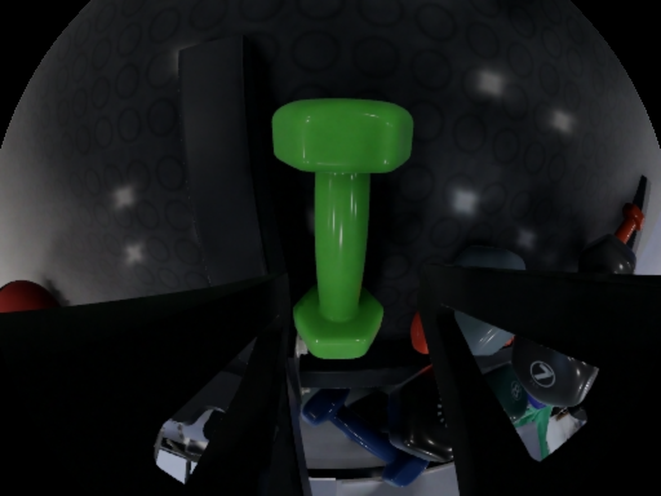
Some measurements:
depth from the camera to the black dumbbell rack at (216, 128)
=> The z-distance from the camera to the black dumbbell rack at (216, 128) is 10.2 cm.
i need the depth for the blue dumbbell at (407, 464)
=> The camera is separated from the blue dumbbell at (407, 464) by 18.0 cm.
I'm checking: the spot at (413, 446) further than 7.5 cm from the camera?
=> yes
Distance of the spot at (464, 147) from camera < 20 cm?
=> yes
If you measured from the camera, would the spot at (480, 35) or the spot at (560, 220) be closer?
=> Between the spot at (480, 35) and the spot at (560, 220), the one more in the foreground is the spot at (480, 35).
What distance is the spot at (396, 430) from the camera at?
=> The spot at (396, 430) has a depth from the camera of 14.6 cm.
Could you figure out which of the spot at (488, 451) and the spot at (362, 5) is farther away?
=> Of the spot at (488, 451) and the spot at (362, 5), the camera is farther from the spot at (362, 5).
